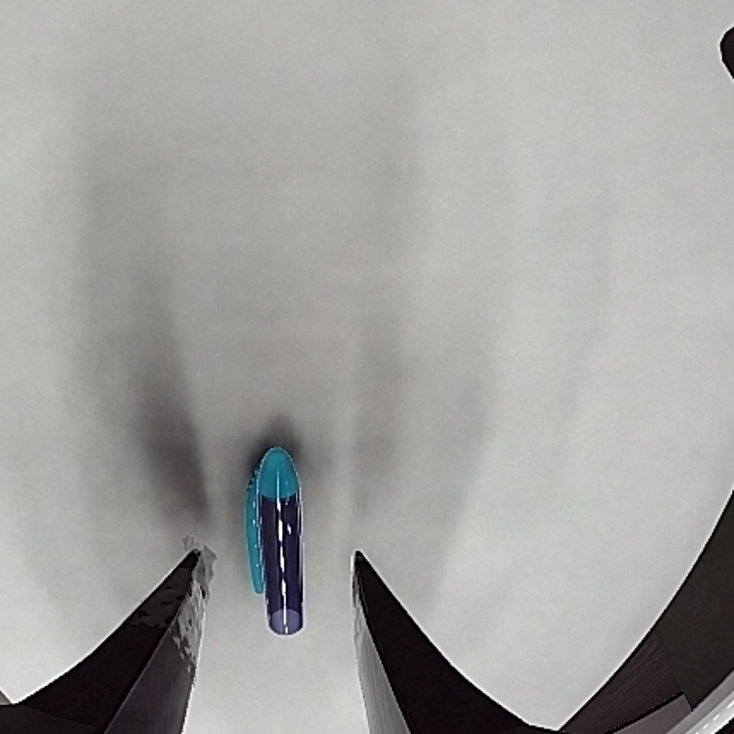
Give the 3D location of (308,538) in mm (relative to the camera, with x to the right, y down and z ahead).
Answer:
(-16, 50, 111)

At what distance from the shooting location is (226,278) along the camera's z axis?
8.5 cm

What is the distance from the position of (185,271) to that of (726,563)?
1.697ft

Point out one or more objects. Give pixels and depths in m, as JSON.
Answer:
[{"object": "pen cap", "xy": [283, 597], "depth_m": 0.101}]

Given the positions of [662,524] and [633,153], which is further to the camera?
[662,524]

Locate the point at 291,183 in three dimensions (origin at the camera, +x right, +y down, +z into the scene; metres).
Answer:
(-0.015, -0.039, 0.081)

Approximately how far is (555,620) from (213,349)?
0.596 ft

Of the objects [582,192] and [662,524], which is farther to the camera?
[662,524]

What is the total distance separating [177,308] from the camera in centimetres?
8.5

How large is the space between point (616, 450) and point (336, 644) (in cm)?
12.2

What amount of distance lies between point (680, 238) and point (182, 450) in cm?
16.0

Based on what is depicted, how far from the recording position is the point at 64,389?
8.5cm

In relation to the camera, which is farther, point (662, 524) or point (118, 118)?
point (662, 524)

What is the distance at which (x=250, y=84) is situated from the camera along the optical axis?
0.235 feet

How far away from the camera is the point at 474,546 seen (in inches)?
4.81

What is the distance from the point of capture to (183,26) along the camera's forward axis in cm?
6.4

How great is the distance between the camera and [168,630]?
0.063 metres

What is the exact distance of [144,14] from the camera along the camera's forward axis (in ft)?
0.197
